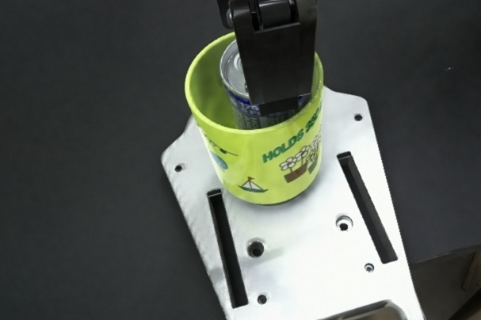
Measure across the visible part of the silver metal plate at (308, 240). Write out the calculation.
Real size ≈ 14.7 cm
Edge pixels: (208, 275), (397, 220)
Size in the image = √((397 - 208)² + (275 - 220)²) = 197 px
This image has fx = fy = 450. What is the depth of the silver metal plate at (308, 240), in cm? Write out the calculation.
Depth = focal length × real size / size in the image = 450 × 14.7 / 197 = 33.6 cm
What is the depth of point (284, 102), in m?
0.235
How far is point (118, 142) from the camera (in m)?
0.429
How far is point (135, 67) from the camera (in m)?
0.480
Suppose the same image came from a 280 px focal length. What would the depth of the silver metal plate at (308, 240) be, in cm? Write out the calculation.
Depth = focal length × real size / size in the image = 280 × 14.7 / 197 = 20.9 cm
